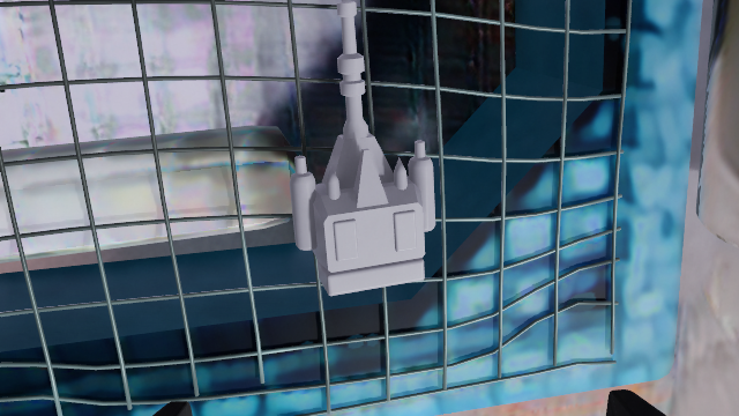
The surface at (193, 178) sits 0.182m from the camera.
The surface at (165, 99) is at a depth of 0.218m.
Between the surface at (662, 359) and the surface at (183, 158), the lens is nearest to the surface at (183, 158).
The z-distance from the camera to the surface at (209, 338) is 0.193m.
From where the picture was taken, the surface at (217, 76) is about 0.174m away.
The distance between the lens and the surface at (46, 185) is 0.174m.
